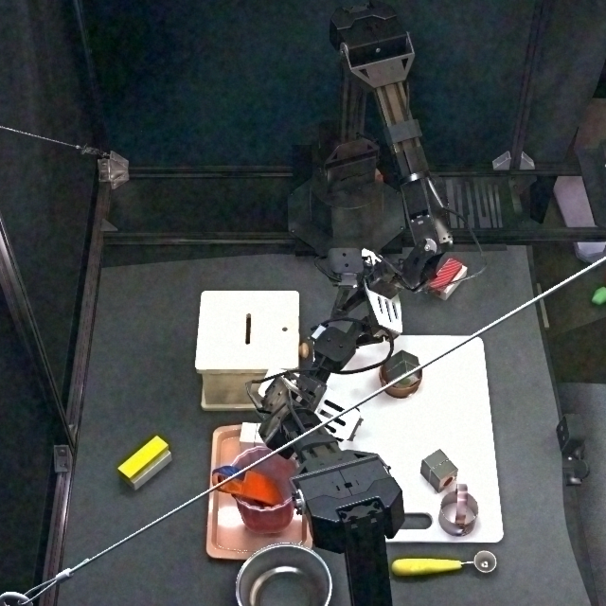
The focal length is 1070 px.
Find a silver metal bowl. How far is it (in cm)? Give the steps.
Location: (264, 565)
Opposite edges: (237, 574), (330, 574)
Size in pixels = 330 − 237 = 93 px
Physical size ≈ 12.3 cm
Distance from the camera = focal length × physical size ÷ size in pixels = 1070 × 12.3 ÷ 93 = 141.5 cm
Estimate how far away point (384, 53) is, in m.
1.52
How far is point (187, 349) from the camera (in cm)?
170.9
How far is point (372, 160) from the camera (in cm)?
178.3
